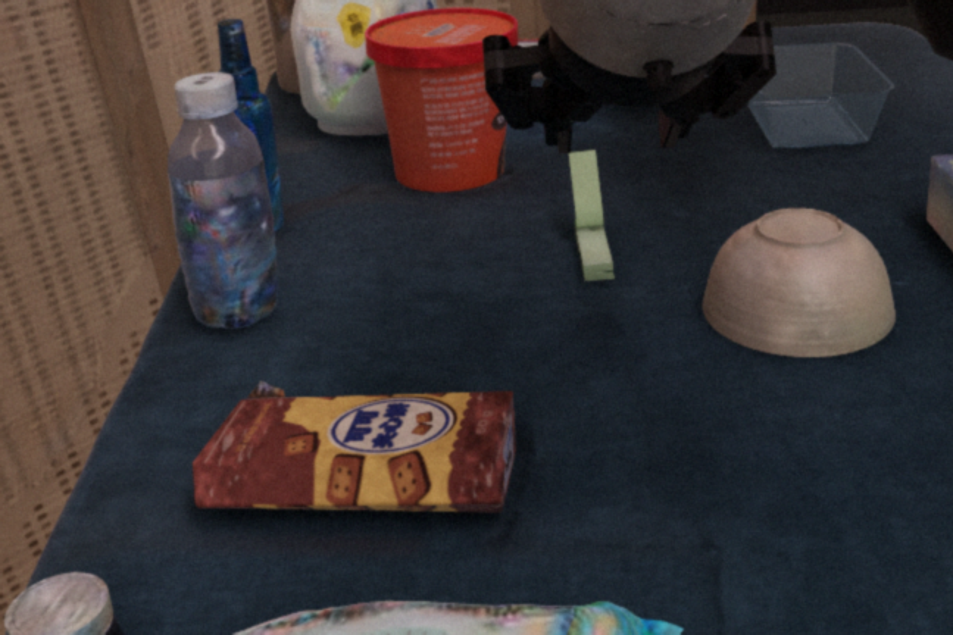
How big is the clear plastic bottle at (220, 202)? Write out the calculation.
Physical span ≈ 12.9 cm
Endpoints: (208, 119), (238, 327)
Span in the image = sqrt((238 - 208)^2 + (327 - 119)^2) = 210 px
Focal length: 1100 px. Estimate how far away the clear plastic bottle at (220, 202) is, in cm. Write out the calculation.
Depth = focal length * physical span / span in the image = 1100 * 12.9 / 210 = 67.6 cm
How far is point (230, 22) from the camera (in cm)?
73.2
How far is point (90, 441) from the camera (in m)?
1.392
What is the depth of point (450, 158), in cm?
84.4
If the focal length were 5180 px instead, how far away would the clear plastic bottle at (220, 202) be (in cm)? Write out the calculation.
Depth = focal length * physical span / span in the image = 5180 * 12.9 / 210 = 318.2 cm
